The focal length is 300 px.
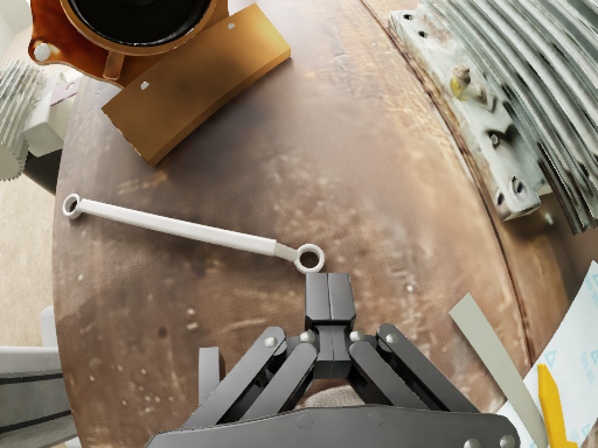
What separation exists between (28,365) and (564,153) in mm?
741

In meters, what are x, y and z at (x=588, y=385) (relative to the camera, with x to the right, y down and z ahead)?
(0.286, 0.160, 0.163)

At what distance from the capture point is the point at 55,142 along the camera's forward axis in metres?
0.619

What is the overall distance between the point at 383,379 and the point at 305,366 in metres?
0.021

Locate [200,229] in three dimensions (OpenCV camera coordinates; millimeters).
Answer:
(-65, 3, 189)

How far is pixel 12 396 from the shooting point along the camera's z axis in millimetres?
256

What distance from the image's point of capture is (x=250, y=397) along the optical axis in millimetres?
76

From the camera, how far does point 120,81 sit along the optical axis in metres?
0.196

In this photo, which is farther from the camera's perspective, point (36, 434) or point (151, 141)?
point (36, 434)

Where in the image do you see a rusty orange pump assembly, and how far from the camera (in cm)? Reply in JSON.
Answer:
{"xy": [172, 61], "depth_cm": 21.0}

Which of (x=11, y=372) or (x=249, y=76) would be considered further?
(x=11, y=372)

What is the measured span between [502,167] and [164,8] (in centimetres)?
32.3

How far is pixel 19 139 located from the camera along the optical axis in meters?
0.514

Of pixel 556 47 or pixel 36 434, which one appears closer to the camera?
pixel 556 47

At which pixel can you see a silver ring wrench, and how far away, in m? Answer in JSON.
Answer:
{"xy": [251, 246], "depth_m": 0.186}

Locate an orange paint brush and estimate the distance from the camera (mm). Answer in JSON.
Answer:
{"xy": [551, 394], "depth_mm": 154}

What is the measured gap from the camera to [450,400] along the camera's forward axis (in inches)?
2.39

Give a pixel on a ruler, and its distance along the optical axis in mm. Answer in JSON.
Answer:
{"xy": [520, 397], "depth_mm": 164}

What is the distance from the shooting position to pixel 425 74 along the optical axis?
270mm

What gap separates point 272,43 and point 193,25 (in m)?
0.082

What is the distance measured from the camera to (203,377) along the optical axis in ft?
0.233
